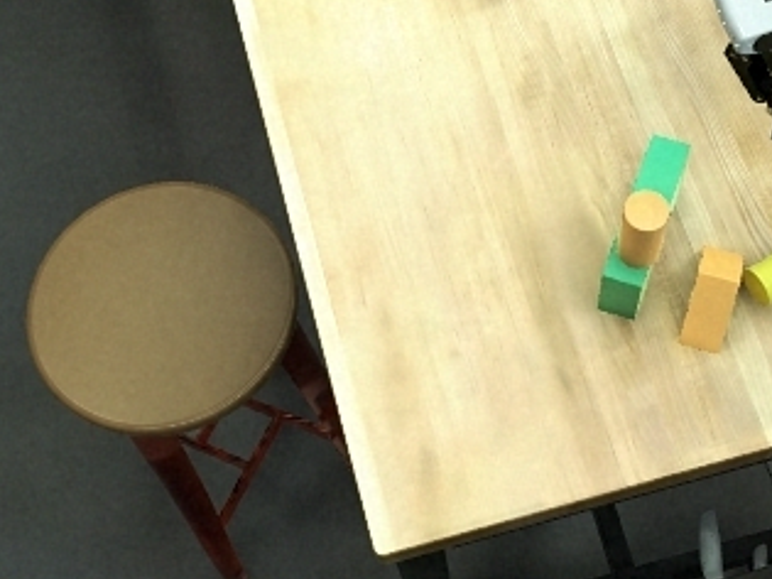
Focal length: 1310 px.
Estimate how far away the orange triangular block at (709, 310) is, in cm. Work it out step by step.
Real span ≈ 9.9 cm
Opposite edges: (698, 350), (726, 250)
Apparent span = √((726 - 698)² + (350 - 250)²) = 104 px
Depth = focal length · real span / apparent span = 1310 · 9.9 / 104 = 124.7 cm
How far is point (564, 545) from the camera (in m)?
2.12
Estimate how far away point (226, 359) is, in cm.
155.4
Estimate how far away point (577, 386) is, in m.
1.19
